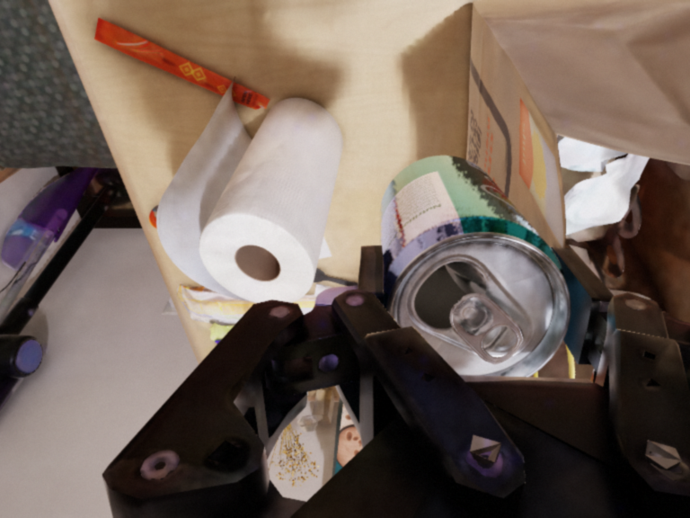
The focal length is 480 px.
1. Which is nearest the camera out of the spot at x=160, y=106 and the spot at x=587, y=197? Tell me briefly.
Pretty sure it's the spot at x=587, y=197.
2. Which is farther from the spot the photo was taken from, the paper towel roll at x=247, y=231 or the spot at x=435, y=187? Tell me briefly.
The paper towel roll at x=247, y=231 is further away.
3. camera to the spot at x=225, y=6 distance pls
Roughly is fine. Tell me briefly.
Looks like 58 cm.
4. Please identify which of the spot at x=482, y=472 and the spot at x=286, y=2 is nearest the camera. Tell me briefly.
Should be the spot at x=482, y=472.
